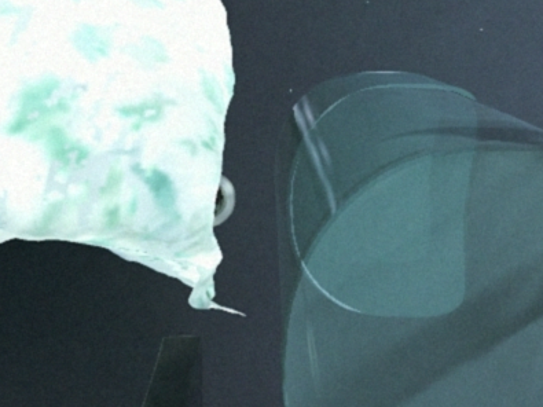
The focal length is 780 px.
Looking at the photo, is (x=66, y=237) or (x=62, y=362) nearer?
(x=66, y=237)

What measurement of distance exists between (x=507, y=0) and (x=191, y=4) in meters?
0.188

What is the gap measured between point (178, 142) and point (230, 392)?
0.246 metres

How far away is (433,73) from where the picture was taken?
364 millimetres

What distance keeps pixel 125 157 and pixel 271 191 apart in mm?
199

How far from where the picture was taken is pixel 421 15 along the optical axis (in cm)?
35.7

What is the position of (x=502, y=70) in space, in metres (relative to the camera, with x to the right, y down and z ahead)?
(0.110, -0.063, 0.365)

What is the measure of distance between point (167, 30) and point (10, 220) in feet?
0.207

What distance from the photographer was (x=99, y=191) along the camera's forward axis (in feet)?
0.597

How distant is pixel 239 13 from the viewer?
355 mm

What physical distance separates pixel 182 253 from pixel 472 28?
0.226 meters

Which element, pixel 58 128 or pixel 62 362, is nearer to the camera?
pixel 58 128

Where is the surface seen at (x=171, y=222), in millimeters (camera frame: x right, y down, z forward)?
(-23, 4, 181)

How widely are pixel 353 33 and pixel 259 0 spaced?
46mm

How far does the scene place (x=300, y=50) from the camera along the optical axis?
0.359 meters

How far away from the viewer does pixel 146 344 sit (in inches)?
15.44

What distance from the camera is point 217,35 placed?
22.6 cm

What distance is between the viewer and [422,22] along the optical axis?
35.8cm

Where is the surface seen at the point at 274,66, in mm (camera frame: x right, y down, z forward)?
(1, -64, 361)

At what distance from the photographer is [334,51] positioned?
0.360 metres
